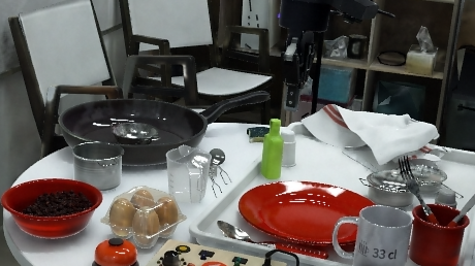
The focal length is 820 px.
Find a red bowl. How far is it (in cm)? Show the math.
Location: (65, 224)
Opposite edges: (4, 208), (96, 208)
Size in the image = 96 - 4 = 92 px
Real size ≈ 14.5 cm
Distance = focal length · real size / size in the image = 820 · 14.5 / 92 = 129.2 cm
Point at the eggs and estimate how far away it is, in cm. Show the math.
Location: (154, 213)
Opposite edges: (121, 193), (166, 238)
Size in the image = √((166 - 121)² + (238 - 193)²) = 64 px
Real size ≈ 10.4 cm
Distance = focal length · real size / size in the image = 820 · 10.4 / 64 = 133.2 cm
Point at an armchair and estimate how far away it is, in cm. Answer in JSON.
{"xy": [162, 40], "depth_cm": 317.1}
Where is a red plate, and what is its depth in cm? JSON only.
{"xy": [294, 220], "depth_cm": 144.8}
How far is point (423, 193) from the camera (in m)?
1.61
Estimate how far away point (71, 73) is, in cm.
292.6
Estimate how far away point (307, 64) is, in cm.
124.5
